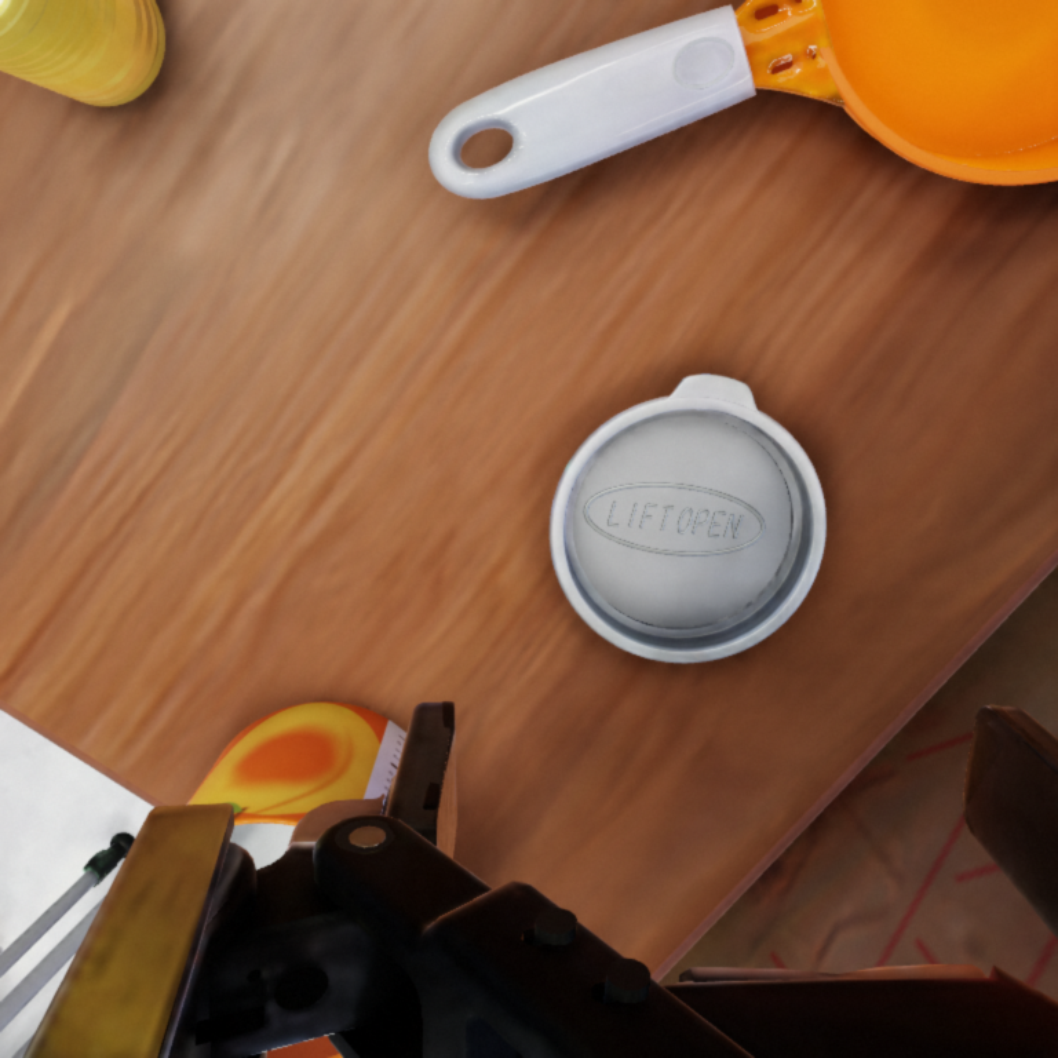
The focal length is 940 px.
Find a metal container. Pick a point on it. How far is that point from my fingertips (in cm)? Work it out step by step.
Where the fingertips would meet: pixel (701, 716), depth: about 16.8 cm
Metal container: pixel (693, 517), depth: about 23.0 cm
Ahead = object depth - fingertip depth = 23.0 - 16.8 = 6.2 cm
Right of the fingertips: about 1.0 cm
Down from the fingertips: about -3.7 cm
Total distance = sqrt(ahead^2 + right^2 + down^2) = sqrt(6.2^2 + 1.0^2 + (-3.7)^2) = 7.3 cm
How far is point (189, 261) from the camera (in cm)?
21.7
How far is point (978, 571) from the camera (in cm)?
23.5
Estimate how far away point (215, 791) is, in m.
0.208
